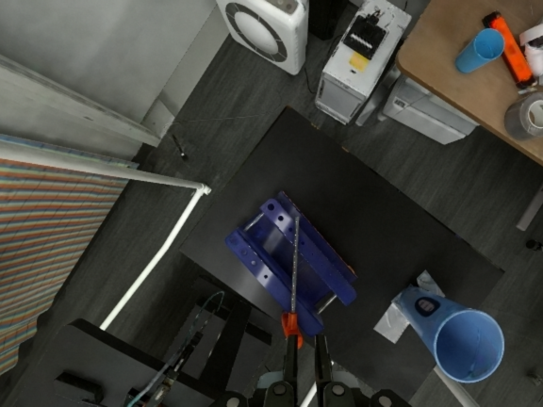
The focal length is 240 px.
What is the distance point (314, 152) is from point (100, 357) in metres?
0.50

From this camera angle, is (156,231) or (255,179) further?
(156,231)

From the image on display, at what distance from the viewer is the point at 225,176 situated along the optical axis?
1.42 meters

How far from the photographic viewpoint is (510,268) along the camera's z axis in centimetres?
127.3

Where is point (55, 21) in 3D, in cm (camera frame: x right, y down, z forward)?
(-67.5, -58.1, 85.3)

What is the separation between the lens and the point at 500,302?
50.50 inches

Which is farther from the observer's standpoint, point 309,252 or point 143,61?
point 143,61

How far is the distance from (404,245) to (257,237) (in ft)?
0.86

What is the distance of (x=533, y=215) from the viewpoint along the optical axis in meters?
1.23

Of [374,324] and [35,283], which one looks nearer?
[374,324]

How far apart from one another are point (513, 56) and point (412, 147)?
2.460ft

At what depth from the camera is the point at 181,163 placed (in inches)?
56.64

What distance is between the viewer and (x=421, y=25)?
0.62 metres

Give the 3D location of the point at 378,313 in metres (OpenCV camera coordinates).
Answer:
(0.195, 0.197, 0.411)

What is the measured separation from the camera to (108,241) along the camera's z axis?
4.874 feet

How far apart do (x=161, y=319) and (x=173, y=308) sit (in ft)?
0.31

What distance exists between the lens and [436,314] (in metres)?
0.29
